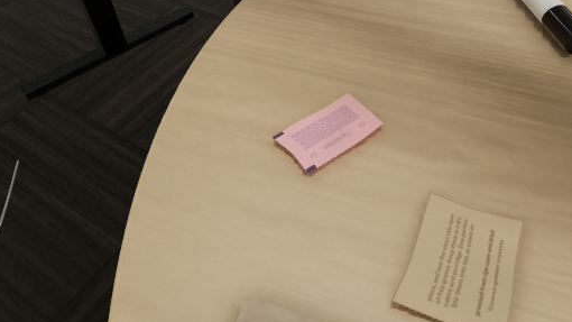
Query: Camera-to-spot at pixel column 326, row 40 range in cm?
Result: 31.1 cm
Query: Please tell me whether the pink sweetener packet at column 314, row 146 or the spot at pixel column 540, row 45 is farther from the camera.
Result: the spot at pixel column 540, row 45
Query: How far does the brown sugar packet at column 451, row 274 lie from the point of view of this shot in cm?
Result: 19.7 cm
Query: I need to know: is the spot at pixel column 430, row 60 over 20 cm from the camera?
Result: yes
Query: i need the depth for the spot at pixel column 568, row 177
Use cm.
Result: 23.2 cm
